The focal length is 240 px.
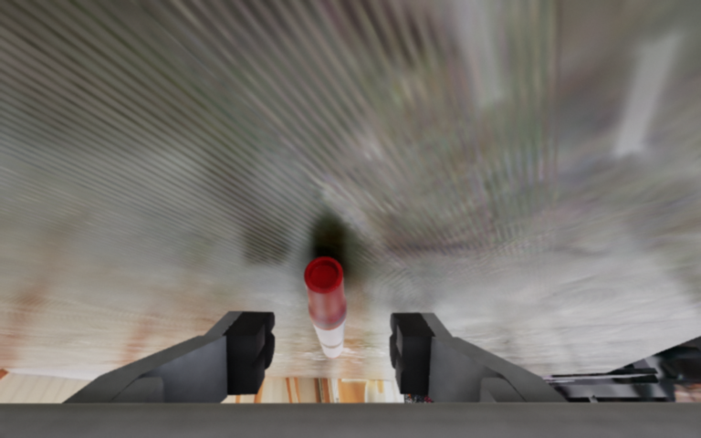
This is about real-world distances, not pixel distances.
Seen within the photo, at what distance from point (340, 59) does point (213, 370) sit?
0.251 feet

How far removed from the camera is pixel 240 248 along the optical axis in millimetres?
65

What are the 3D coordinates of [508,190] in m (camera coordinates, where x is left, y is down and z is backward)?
(-0.032, -0.006, -0.048)

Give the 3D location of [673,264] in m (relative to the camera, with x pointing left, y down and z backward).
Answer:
(-0.106, 0.015, -0.078)

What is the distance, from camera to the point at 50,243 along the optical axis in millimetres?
61

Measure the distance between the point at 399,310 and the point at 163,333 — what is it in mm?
153

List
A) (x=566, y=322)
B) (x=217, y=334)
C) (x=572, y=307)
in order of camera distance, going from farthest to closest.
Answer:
(x=566, y=322), (x=572, y=307), (x=217, y=334)

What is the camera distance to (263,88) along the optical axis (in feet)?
0.101

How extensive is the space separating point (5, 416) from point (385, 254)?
69 millimetres

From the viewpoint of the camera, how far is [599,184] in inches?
1.84

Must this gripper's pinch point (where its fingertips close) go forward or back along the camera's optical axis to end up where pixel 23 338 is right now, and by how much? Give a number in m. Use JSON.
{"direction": "forward", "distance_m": 0.075}

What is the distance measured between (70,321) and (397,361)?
0.172 metres

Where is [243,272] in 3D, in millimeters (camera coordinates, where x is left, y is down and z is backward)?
(35, 18, -78)

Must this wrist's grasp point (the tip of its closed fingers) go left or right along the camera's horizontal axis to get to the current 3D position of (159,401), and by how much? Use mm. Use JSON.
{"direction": "left", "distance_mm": 31}

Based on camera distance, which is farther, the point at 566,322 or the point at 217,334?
the point at 566,322

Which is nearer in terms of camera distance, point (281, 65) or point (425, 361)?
point (281, 65)

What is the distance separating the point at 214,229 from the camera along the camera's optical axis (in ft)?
0.188

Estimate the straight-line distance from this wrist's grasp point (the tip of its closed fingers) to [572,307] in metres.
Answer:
0.122

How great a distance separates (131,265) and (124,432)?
60 mm

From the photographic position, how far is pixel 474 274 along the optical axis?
0.082 metres

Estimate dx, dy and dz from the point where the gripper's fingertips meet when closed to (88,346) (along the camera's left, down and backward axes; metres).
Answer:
(0.203, 0.062, -0.104)

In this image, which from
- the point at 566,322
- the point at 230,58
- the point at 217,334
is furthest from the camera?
the point at 566,322

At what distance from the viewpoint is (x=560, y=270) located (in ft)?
0.266

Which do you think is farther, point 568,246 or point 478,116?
point 568,246

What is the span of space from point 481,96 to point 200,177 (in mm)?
47

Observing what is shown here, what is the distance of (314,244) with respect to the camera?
0.209ft

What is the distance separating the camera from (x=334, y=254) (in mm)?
69
